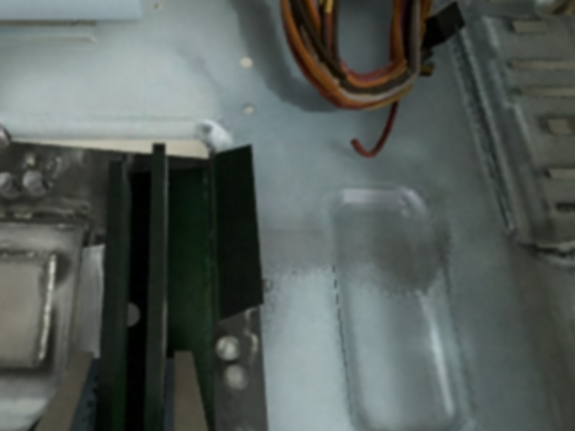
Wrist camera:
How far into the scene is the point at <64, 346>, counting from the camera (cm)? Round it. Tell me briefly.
The point at <64, 346> lies at roughly 10 cm from the camera.

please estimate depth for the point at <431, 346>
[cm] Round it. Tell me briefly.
The distance from the camera to the point at <431, 346> is 14 cm.

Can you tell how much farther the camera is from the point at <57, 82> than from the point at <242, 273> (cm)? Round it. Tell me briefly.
In this image, the point at <57, 82> is behind the point at <242, 273> by roughly 2 cm.

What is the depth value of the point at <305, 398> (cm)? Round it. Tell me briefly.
Relative to the camera, the point at <305, 398> sits at a depth of 13 cm.

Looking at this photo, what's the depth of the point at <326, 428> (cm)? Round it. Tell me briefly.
Relative to the camera, the point at <326, 428> sits at a depth of 12 cm.

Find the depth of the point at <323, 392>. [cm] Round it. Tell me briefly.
Relative to the camera, the point at <323, 392> sits at a depth of 13 cm.

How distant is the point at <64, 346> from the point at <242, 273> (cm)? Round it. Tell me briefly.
The real-world distance between the point at <242, 273> and the point at <64, 346> is approximately 5 cm.

